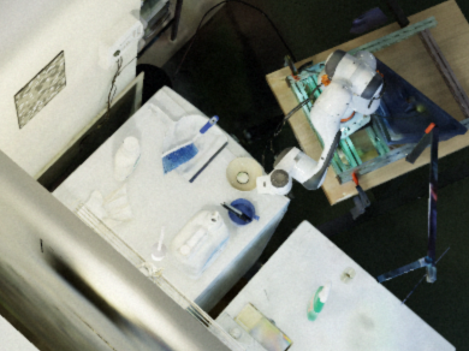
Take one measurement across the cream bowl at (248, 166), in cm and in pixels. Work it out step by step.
Physical size ≈ 13.4 cm
Edges: (236, 189), (250, 158)
Apparent size = √((250 − 236)² + (189 − 158)²) = 34 px
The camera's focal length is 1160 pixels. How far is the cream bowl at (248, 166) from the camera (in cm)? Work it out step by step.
Depth = focal length × physical size ÷ apparent size = 1160 × 13.4 ÷ 34 = 457.2 cm
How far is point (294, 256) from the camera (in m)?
4.545
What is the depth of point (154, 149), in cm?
460.6
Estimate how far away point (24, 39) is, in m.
3.513
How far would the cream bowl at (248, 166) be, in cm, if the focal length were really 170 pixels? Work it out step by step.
Depth = focal length × physical size ÷ apparent size = 170 × 13.4 ÷ 34 = 67.0 cm
